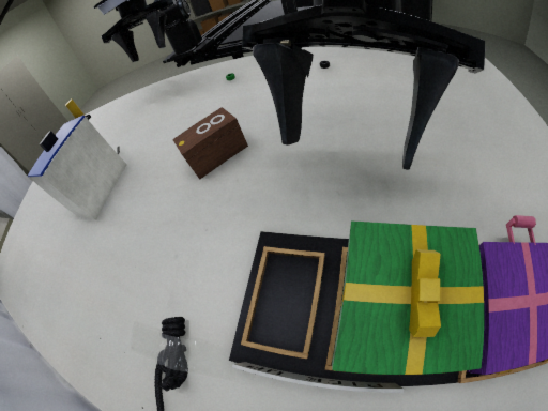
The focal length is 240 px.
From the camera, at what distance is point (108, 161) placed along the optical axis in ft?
1.051

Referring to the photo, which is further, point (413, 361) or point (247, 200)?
point (247, 200)

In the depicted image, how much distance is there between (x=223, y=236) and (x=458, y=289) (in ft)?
0.687

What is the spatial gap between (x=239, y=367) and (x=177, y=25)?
0.716m

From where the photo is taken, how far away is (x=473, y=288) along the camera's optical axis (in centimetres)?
10.0

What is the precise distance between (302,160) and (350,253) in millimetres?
159

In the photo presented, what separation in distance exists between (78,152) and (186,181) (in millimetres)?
182

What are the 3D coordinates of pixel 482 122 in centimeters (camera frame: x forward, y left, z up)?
(24.0, -30.3, 12.1)

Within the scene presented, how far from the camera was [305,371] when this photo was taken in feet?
0.495

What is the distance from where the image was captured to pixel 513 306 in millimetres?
104

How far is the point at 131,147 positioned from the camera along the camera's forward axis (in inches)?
15.37

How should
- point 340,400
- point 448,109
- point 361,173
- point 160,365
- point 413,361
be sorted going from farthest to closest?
point 448,109 → point 361,173 → point 160,365 → point 340,400 → point 413,361

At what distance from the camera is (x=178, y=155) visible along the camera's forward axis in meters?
0.332

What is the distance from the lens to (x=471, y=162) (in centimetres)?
21.4

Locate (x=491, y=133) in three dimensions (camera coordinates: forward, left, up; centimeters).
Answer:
(22.7, -30.6, 10.2)

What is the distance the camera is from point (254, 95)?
0.372 m

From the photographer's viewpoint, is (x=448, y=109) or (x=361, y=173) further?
(x=448, y=109)
